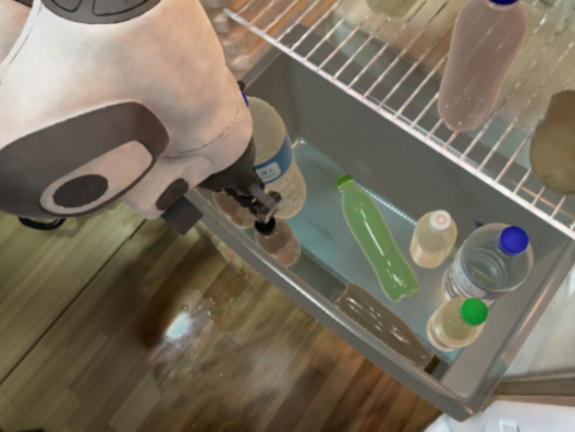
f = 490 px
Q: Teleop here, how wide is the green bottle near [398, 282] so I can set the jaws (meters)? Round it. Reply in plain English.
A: About 0.05 metres across.
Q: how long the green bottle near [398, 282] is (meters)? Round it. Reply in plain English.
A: It's about 0.22 metres long.
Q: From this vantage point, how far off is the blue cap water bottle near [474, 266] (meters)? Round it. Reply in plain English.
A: It's about 0.57 metres away.
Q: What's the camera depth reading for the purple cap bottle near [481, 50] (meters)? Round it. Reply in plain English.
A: Somewhere near 0.39 metres.
